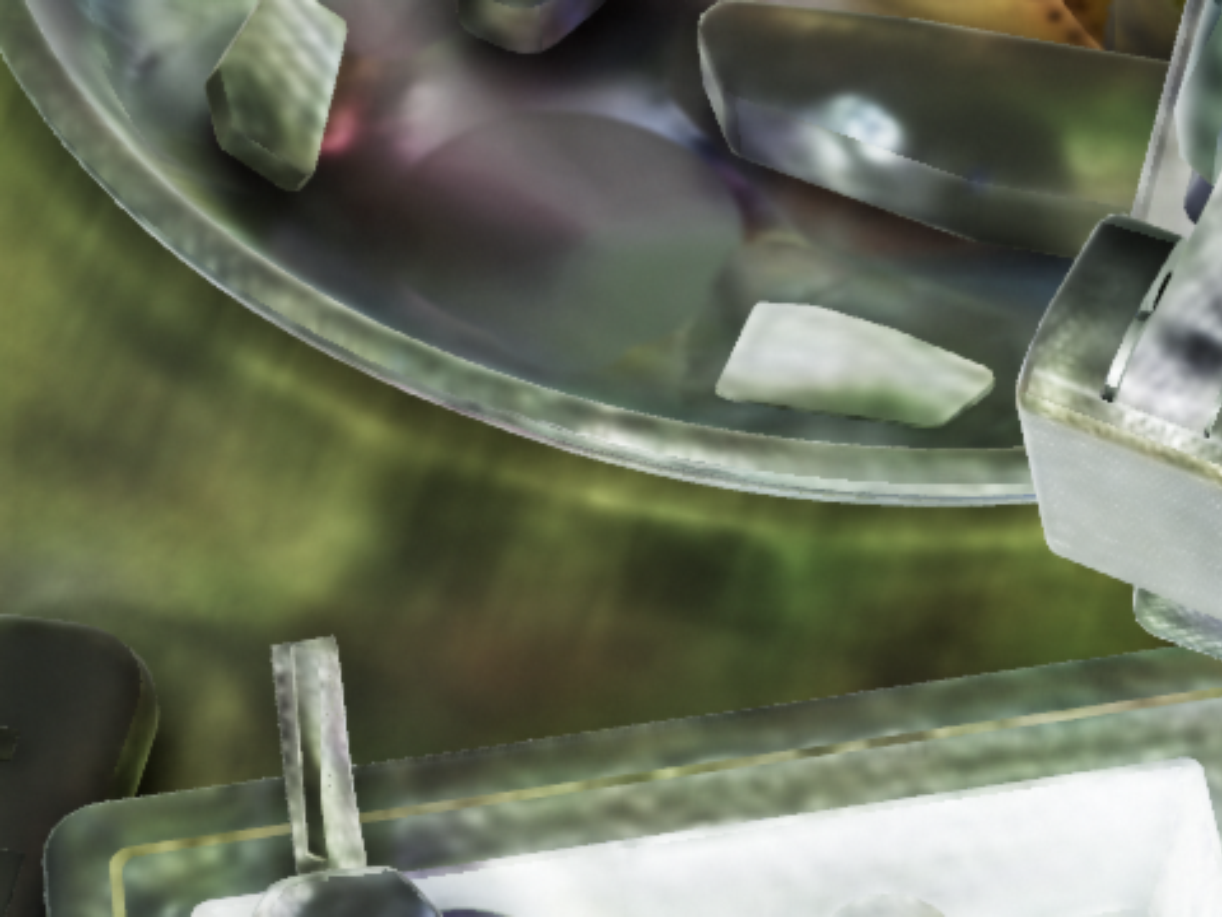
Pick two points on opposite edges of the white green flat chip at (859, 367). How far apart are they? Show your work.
Actual size ~ 3.6 cm
Edge pixels: (736, 347), (989, 389)
Apparent size = sqrt((989 - 736)**2 + (389 - 347)**2) = 256 px
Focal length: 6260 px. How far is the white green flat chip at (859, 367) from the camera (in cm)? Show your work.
Distance = focal length * actual size / apparent size = 6260 * 3.6 / 256 = 88.0 cm
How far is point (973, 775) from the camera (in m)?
0.792
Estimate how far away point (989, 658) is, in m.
0.837
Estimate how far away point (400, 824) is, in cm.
79.2
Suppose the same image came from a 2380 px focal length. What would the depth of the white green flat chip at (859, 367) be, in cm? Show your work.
Distance = focal length * actual size / apparent size = 2380 * 3.6 / 256 = 33.5 cm
